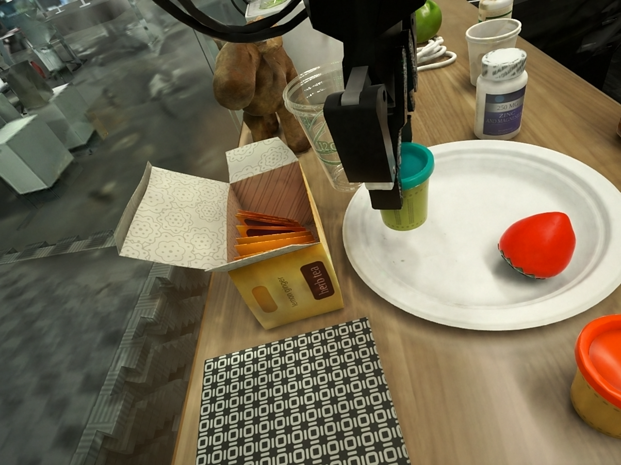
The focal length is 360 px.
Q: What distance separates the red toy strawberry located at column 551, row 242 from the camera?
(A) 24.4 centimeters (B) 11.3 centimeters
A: (A)
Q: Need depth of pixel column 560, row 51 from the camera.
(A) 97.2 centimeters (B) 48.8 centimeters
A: (A)
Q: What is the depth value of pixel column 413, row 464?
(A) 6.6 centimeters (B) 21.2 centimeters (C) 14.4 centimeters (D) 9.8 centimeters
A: (B)
